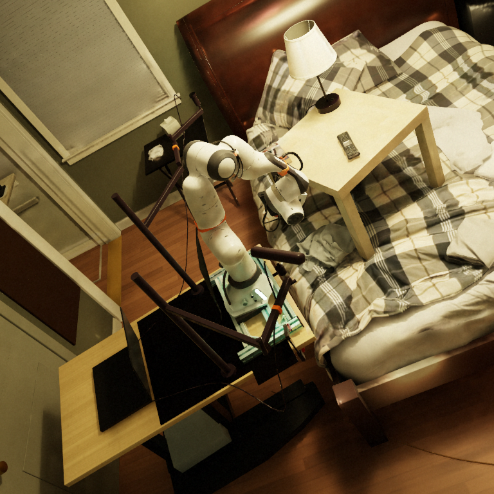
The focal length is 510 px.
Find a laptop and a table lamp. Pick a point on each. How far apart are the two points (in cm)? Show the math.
Laptop: at (130, 382), depth ≈ 217.7 cm
Table lamp: at (303, 54), depth ≈ 218.9 cm
Gap in the image plane ≈ 158.6 cm
Depth gap = 218.9 - 217.7 = 1.2 cm
Distance = √(gap in the image plane² + depth gap²) = √(158.6² + 1.2²) = 158.6 cm
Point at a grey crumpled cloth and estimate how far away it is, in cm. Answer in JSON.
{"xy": [341, 243], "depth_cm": 233.8}
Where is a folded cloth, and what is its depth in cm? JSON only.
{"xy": [475, 234], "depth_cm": 203.8}
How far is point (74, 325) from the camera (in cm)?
321.0
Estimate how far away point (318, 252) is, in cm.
233.6
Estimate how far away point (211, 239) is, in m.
1.87
